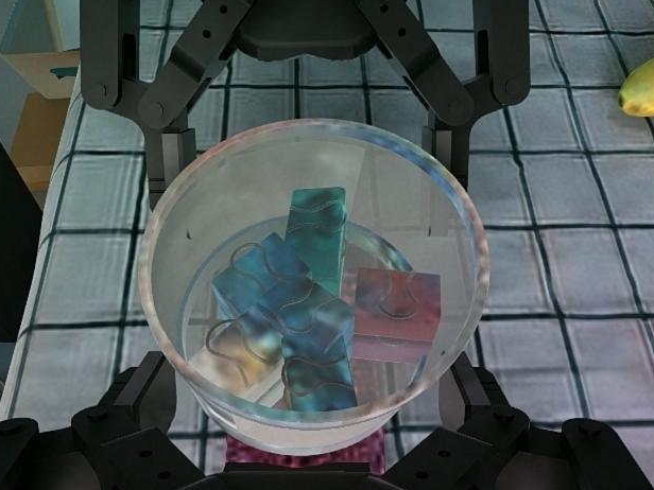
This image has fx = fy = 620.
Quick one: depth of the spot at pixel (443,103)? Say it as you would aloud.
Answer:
eight inches
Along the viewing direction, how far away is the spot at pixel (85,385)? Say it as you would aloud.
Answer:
ten inches
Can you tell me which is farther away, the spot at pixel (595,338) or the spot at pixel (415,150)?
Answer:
the spot at pixel (595,338)
